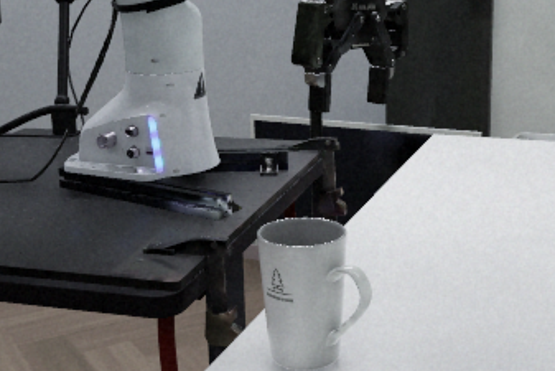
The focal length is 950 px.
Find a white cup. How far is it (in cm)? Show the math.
Pixel: (303, 294)
Edges: (309, 217), (325, 367)
Apparent size = √((325 - 309)² + (367 - 217)²) = 151 px
True size ≈ 14.3 cm
Distance from the camera = focal length × true size / apparent size = 950 × 14.3 / 151 = 90.0 cm
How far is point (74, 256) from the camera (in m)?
1.111
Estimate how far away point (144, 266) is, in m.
1.073
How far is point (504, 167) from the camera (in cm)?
156.8
